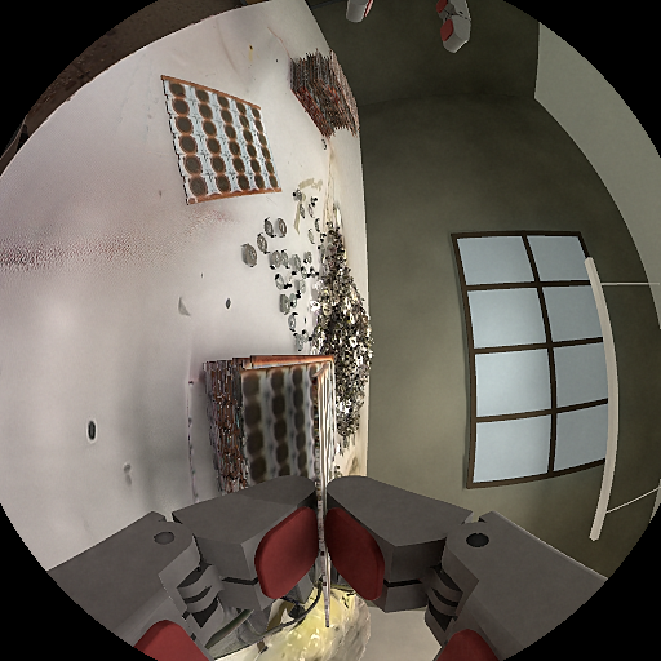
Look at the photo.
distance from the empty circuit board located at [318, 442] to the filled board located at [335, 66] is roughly 52.5 cm
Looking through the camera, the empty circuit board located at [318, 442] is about 6.9 cm away.
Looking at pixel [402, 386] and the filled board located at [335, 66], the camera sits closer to the filled board located at [335, 66].
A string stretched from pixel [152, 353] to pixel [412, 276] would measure 166.5 cm.
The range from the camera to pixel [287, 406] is 18.7 cm.
